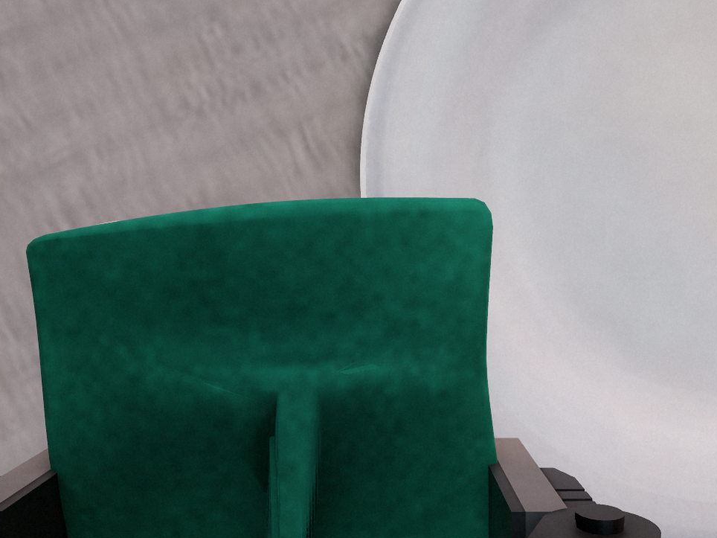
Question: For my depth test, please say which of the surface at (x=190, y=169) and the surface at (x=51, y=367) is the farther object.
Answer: The surface at (x=190, y=169), by depth.

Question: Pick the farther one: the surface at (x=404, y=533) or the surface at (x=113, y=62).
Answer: It would be the surface at (x=113, y=62).

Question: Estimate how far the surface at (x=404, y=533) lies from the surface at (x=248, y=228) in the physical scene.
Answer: I get 4.7 cm.

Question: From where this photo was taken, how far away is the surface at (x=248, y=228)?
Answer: It's 9.9 cm away.

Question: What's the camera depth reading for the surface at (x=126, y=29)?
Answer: 19.2 cm or so.

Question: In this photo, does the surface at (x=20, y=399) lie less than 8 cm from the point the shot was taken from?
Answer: no

